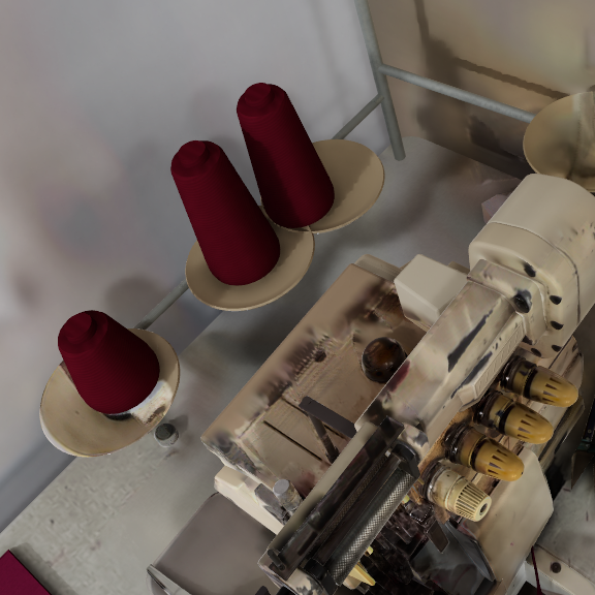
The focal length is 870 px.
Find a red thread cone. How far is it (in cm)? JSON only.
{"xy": [296, 163], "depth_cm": 66.5}
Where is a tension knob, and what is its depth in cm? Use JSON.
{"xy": [447, 492], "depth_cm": 47.0}
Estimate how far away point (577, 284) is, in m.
0.431
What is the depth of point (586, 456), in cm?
64.1
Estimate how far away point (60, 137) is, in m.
0.658
